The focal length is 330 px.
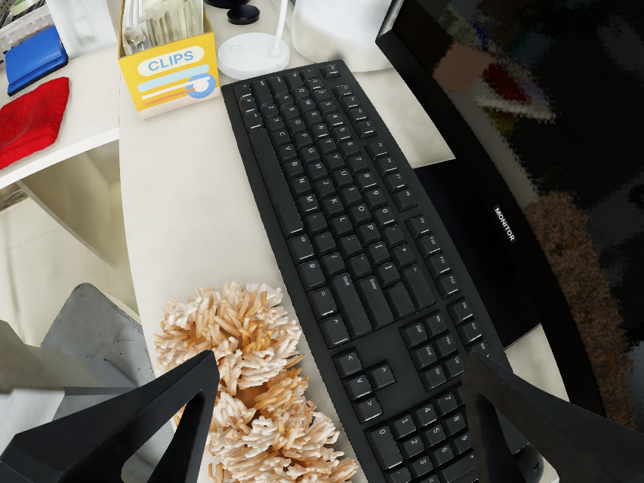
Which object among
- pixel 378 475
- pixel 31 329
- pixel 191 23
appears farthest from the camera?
pixel 31 329

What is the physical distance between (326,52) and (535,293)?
0.344m

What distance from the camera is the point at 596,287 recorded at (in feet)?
0.503

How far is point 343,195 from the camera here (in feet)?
0.942

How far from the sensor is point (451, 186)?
0.321 meters

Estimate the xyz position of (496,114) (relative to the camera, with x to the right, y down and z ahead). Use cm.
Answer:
(12.1, -8.8, 19.8)

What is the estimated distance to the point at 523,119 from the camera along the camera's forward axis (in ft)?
0.586

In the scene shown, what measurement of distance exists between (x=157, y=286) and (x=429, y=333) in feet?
0.751

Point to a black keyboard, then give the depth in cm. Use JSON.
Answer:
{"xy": [304, 130], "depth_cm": 31.4}

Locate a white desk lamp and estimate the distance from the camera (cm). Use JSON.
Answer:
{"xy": [267, 48], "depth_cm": 37.2}

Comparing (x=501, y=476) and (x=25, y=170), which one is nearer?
(x=501, y=476)

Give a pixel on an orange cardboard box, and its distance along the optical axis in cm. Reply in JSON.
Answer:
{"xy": [183, 67], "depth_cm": 29.1}

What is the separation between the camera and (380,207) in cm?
29.0

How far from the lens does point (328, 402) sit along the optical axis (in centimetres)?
24.3

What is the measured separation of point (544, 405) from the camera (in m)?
0.059

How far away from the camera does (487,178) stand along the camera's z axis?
22.0cm

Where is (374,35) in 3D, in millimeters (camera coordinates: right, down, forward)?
(60, -240, 334)

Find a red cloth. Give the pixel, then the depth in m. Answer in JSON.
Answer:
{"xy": [15, 127], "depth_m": 0.289}

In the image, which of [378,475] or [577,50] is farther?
[378,475]

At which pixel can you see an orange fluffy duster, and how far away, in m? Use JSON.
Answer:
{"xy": [241, 339], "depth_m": 0.212}

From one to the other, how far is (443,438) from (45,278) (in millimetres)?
1292

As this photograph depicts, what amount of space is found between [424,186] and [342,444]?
0.246m
